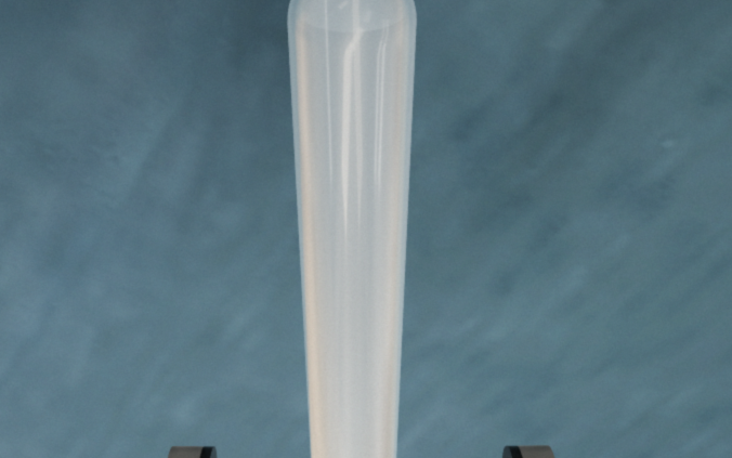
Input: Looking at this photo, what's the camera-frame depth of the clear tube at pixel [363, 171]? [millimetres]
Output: Looks like 149 mm.
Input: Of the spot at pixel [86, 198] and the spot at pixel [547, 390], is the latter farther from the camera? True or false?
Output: true
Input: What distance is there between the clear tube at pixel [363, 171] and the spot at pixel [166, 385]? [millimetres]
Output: I get 96 mm.
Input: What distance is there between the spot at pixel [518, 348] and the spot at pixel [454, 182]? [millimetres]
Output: Roughly 53 mm in a straight line.
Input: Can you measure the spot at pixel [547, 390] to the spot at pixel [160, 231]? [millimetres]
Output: It comes to 103 mm.
